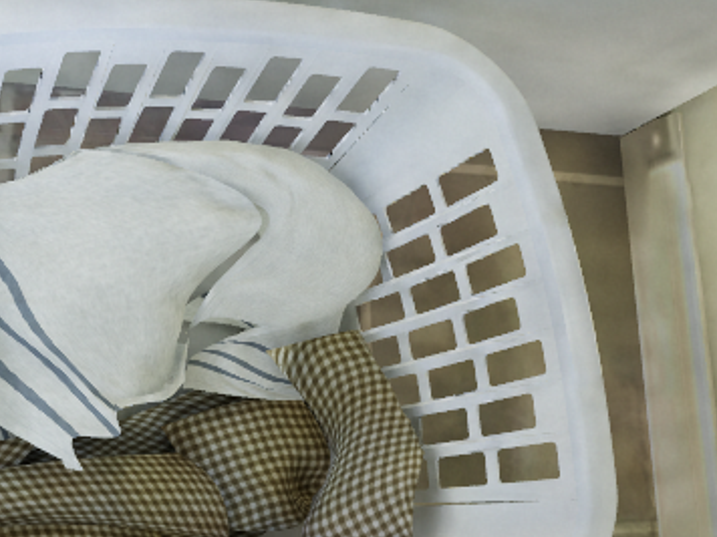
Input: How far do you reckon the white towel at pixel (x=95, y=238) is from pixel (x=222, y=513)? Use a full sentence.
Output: Between the white towel at pixel (x=95, y=238) and pixel (x=222, y=513), the distance is 22.2 cm.
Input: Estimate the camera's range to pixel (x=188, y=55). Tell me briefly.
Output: Along the camera's viewing axis, pixel (x=188, y=55) is 92.3 cm out.
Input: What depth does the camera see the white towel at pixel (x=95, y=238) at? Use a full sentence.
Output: The camera sees the white towel at pixel (x=95, y=238) at a depth of 83.3 cm.
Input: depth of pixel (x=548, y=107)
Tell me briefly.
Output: Along the camera's viewing axis, pixel (x=548, y=107) is 108.4 cm out.
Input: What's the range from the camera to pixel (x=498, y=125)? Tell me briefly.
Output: Measured from the camera, pixel (x=498, y=125) is 82.8 cm away.
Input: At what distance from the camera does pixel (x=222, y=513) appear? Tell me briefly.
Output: By my estimate, pixel (x=222, y=513) is 89.8 cm from the camera.
